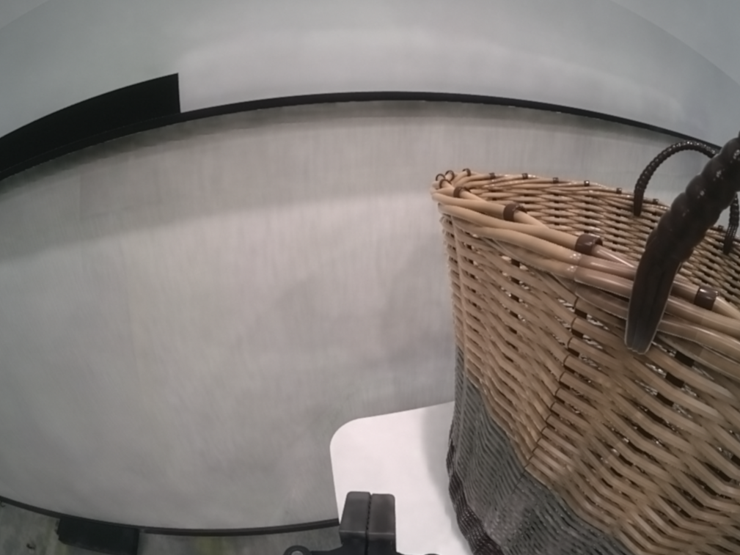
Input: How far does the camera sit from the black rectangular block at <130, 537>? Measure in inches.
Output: The black rectangular block at <130, 537> sits about 24.3 in away.
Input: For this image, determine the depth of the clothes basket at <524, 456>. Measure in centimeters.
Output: Somewhere near 15.5 cm.
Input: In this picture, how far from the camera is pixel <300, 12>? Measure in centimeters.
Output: Around 27.7 cm.
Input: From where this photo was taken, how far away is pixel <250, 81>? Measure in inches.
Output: 11.9 in or so.
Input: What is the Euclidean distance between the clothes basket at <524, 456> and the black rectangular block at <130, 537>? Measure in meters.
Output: Approximately 1.127 m.
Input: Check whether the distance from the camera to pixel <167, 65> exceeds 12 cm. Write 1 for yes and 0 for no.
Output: 1
